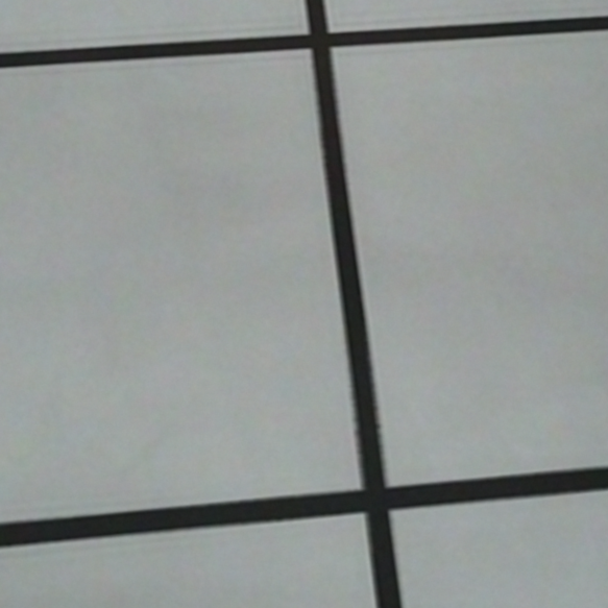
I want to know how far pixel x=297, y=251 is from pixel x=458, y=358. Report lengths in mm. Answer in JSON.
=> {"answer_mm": 36}
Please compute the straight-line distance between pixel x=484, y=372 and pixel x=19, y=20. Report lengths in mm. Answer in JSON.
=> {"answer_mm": 122}
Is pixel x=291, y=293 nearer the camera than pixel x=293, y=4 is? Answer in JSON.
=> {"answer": true}
